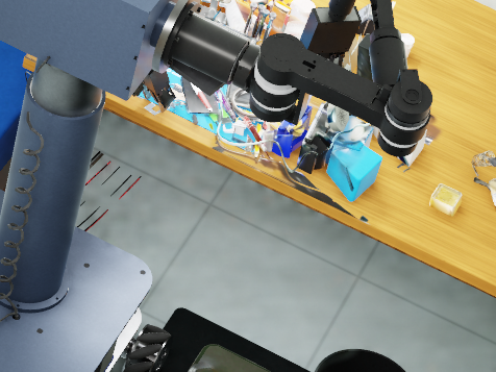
> Grasp planning: width of the yellow flux box at <448, 197>?
A. 0.06 metres
B. 0.12 metres
C. 0.02 metres
D. 0.03 metres
A
> What distance separates the yellow flux box at <448, 197> from the camera?
A. 2.18 metres
B. 4.47 metres
C. 1.06 metres
B
